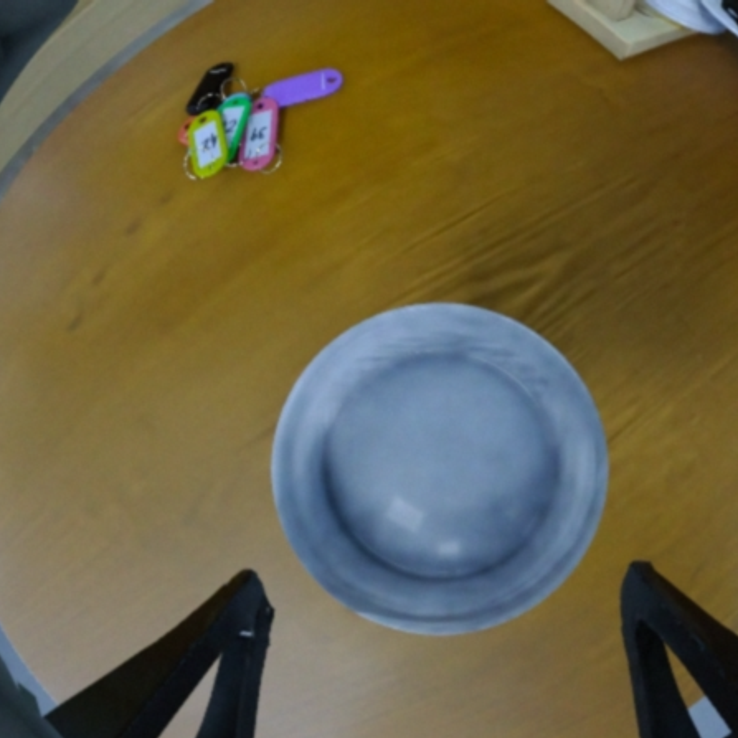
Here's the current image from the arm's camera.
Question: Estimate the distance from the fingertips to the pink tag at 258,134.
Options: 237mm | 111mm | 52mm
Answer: 237mm

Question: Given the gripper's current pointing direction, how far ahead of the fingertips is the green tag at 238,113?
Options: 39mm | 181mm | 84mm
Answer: 181mm

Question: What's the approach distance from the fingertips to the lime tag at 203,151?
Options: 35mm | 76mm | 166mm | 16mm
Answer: 166mm

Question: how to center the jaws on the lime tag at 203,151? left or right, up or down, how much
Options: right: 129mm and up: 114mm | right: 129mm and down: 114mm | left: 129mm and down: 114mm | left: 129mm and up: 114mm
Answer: left: 129mm and up: 114mm

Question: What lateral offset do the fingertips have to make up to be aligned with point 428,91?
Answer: left: 7mm

